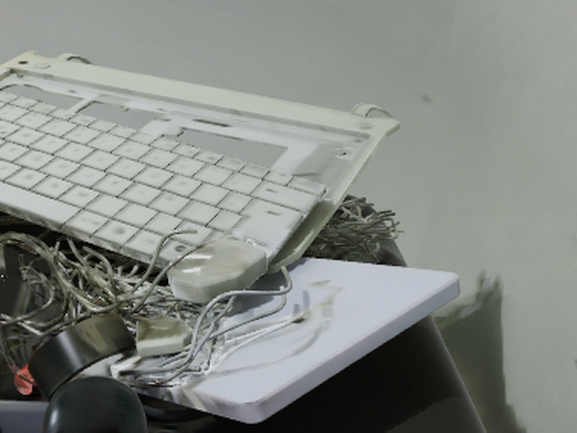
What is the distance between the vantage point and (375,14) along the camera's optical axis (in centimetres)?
83.8

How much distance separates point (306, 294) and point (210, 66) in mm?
465

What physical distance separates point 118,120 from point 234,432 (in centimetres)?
49.4

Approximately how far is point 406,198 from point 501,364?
222 millimetres

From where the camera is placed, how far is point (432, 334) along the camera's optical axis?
1.542ft

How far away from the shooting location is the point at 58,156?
482mm

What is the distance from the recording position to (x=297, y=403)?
40.3 centimetres

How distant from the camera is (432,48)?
0.865 m

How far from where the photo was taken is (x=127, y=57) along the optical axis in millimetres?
802

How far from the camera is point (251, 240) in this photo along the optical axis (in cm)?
41.8

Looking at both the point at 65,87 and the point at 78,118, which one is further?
the point at 65,87

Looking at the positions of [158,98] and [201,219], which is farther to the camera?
[158,98]

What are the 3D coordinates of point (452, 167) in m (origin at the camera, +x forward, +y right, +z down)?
(0.873, 0.164, -0.049)

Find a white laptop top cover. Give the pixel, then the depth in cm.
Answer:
(331, 159), 51.9 cm

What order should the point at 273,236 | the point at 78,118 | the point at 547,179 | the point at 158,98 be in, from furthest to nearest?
the point at 547,179 → the point at 158,98 → the point at 78,118 → the point at 273,236

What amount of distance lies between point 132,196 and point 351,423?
0.521 ft

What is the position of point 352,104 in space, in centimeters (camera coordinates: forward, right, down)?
(87.0, 6.4, -11.0)

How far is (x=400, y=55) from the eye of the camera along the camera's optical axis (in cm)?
86.1
